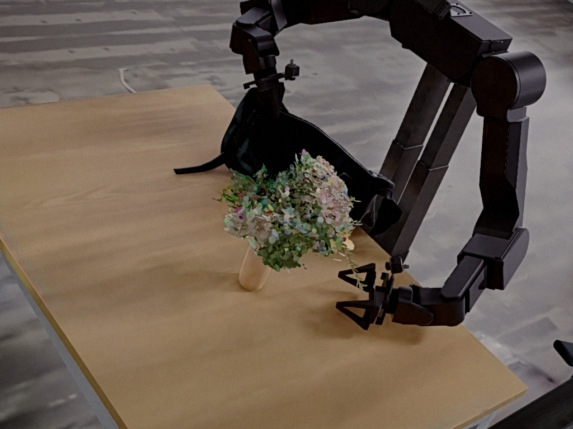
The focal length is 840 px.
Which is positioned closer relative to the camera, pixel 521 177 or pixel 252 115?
pixel 521 177

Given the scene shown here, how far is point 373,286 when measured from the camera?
1796 millimetres

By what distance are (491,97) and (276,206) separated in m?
0.544

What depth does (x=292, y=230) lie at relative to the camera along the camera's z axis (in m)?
1.539

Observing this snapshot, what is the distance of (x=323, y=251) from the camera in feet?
5.089

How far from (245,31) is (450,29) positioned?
47.8 centimetres

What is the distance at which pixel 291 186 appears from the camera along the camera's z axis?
1.623 m

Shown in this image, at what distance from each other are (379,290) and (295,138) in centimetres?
46.5

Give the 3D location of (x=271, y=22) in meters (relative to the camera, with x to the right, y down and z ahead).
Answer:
(-0.037, -0.485, 2.123)

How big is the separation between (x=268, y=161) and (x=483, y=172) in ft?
1.617

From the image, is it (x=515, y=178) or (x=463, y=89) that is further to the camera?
(x=463, y=89)

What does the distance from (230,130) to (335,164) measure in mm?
283

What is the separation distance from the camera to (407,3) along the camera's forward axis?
1888 millimetres

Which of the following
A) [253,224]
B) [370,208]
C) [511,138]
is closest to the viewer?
[253,224]

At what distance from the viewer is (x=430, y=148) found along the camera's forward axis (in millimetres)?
2082

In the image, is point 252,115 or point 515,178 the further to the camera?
point 252,115

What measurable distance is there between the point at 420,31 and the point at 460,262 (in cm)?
52.3

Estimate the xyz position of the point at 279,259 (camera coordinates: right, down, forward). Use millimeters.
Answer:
(-13, 84, 1577)

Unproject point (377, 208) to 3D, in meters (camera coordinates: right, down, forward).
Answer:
(0.244, -0.016, 2.259)

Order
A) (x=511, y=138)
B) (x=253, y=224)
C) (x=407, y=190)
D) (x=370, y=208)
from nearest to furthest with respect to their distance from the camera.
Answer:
1. (x=253, y=224)
2. (x=511, y=138)
3. (x=370, y=208)
4. (x=407, y=190)

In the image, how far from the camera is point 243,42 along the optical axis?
1968mm

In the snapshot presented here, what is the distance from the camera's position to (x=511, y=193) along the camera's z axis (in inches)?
72.39

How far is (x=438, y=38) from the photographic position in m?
1.840
